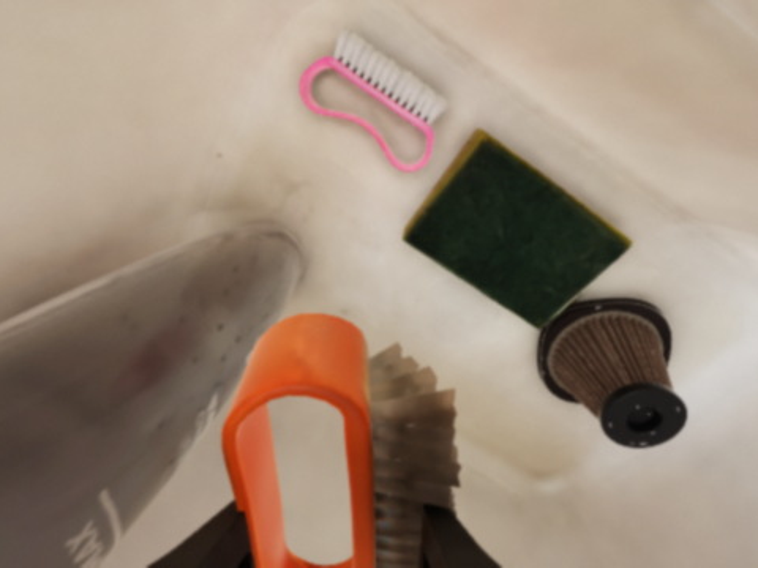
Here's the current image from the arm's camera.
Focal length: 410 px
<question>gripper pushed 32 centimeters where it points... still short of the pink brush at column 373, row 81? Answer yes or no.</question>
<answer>No.</answer>
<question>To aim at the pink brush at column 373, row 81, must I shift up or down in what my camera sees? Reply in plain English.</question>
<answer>Up.</answer>
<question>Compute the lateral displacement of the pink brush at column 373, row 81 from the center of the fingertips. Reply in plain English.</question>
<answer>Close to 0.8 centimeters right.</answer>
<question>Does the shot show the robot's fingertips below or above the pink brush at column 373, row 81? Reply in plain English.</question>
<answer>The robot's fingertips appear below the pink brush at column 373, row 81 in the shot.</answer>
